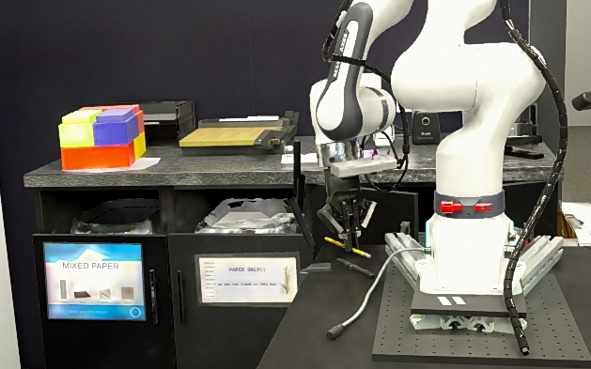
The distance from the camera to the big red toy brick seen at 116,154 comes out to 241 cm.
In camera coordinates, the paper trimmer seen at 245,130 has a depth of 270 cm.
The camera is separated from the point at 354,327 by 142 cm.
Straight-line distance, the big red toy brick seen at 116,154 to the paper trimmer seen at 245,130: 46 cm.
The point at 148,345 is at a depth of 245 cm.
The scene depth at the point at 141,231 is 246 cm.
